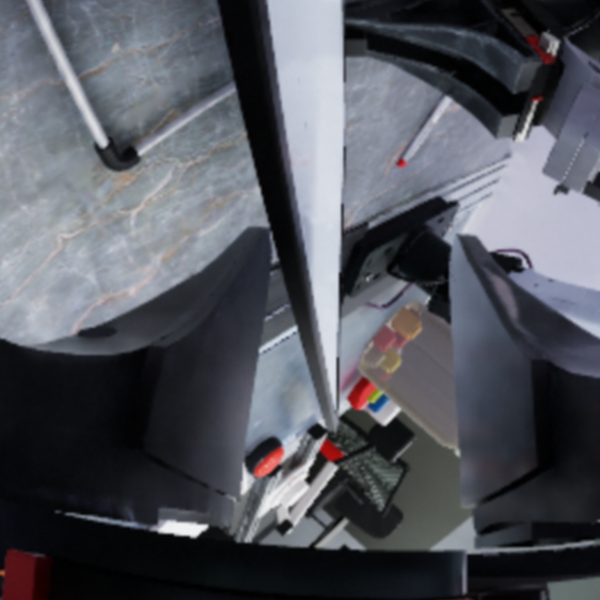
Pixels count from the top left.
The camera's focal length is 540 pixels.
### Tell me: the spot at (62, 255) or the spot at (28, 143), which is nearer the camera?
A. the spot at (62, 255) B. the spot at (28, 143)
B.

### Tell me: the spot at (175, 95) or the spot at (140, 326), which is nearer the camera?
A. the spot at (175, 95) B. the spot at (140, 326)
B.

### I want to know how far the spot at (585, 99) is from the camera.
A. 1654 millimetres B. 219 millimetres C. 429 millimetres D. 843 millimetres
B.

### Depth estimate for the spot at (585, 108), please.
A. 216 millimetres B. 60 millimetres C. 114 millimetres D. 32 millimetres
A.

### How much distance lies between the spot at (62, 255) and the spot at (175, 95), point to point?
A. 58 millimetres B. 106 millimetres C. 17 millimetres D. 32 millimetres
B.

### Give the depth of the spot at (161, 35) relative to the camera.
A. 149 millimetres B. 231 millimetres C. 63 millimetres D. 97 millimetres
B.

